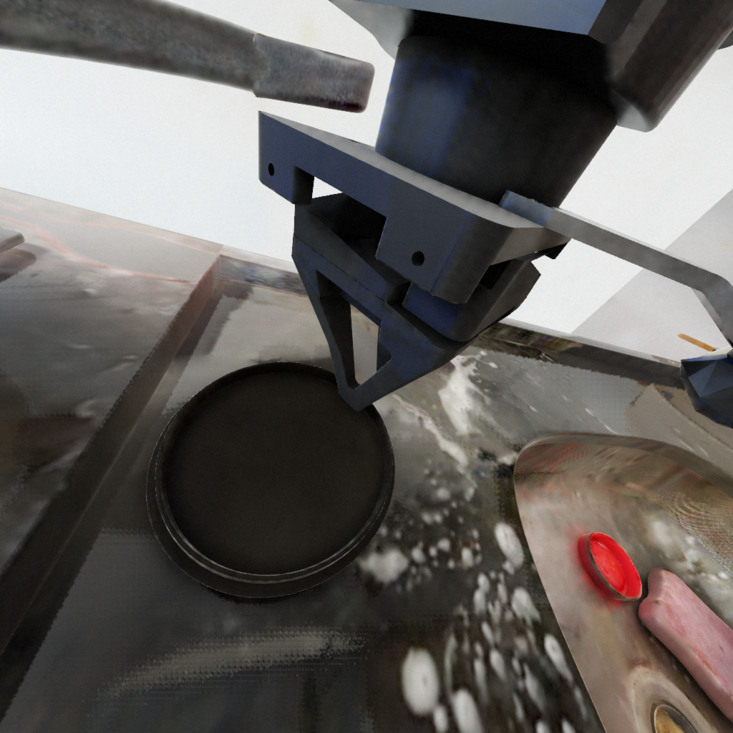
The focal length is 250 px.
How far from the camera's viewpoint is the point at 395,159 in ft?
0.206

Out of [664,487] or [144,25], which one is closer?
[144,25]

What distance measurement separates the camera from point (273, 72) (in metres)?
0.088

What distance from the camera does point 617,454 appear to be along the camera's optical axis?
291 millimetres

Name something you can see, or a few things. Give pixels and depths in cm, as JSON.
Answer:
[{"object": "red jar cap", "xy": [606, 553], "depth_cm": 27.9}, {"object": "black round lid", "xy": [221, 494], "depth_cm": 9.8}, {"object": "pink sponge", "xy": [669, 610], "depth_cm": 23.8}]

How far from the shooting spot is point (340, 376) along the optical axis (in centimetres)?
12.5

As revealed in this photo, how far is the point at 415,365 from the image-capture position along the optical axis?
0.238ft

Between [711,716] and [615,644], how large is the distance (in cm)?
8.1

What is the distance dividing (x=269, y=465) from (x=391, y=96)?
13.0 cm

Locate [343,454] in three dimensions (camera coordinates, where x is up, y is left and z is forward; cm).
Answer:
(-4.4, 1.1, 12.6)

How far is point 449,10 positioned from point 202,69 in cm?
8.5

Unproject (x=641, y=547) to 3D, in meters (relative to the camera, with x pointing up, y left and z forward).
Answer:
(-0.214, -0.326, 0.301)

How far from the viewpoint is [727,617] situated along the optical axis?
0.266 meters

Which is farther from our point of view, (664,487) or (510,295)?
(664,487)

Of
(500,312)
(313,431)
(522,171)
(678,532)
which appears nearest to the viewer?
(522,171)

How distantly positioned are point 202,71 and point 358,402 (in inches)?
5.07

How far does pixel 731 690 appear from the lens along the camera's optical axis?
208 mm

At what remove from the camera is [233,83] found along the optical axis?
0.086 meters
